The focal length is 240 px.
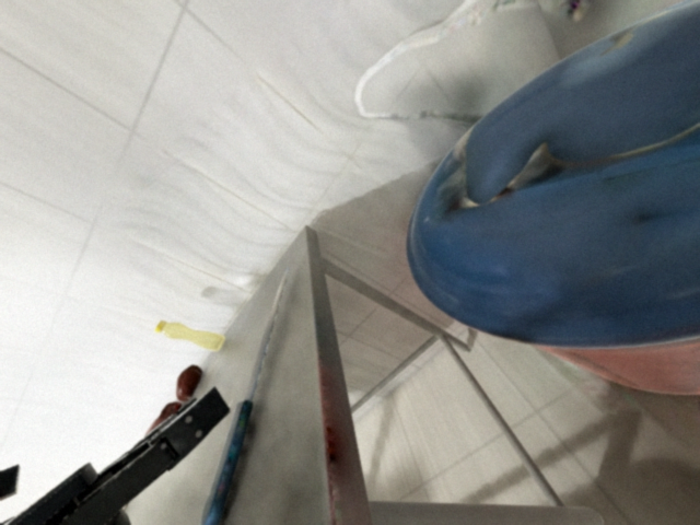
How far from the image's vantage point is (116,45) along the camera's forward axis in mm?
431

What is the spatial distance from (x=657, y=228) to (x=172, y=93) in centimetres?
76.3

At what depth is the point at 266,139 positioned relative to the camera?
0.549 m

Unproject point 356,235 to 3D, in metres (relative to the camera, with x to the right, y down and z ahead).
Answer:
(0.018, -0.081, 0.717)

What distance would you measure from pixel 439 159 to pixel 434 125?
0.085 metres

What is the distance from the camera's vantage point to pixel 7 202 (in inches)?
20.26

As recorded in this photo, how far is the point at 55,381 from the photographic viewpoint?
0.769 metres

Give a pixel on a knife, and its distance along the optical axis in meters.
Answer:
(244, 407), 0.323 meters

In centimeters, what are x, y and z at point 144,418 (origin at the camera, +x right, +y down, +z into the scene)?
(-81.2, 61.7, 93.9)

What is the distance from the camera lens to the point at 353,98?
0.542 m

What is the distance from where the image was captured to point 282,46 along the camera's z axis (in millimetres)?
475

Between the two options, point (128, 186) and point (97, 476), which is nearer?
point (97, 476)

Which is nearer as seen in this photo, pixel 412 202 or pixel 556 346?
pixel 556 346

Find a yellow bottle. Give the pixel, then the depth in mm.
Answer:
(191, 335), 671 mm

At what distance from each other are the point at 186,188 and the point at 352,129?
42.3 centimetres

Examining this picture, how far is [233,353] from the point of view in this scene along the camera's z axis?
0.568m

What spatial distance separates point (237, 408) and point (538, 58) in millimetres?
961

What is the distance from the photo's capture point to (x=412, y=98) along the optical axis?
0.565m
